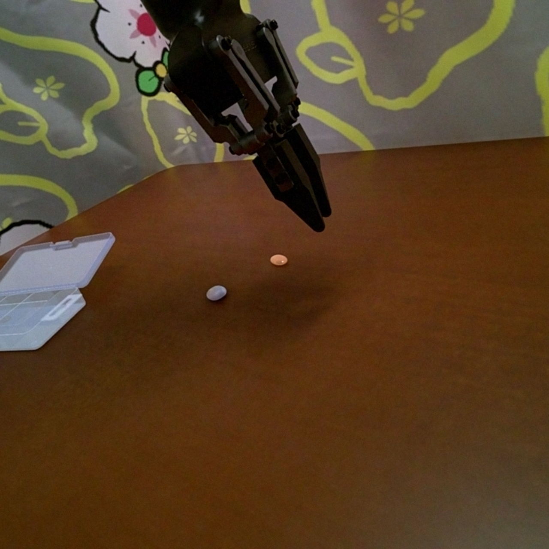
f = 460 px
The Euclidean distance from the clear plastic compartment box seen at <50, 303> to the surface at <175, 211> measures twenty-four centimetres.
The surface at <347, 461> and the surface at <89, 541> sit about twelve centimetres from each other.
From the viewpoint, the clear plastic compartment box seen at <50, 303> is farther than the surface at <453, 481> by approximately twenty-one centimetres.
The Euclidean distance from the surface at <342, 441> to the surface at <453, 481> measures five centimetres.
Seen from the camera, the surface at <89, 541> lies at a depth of twenty-one centimetres.
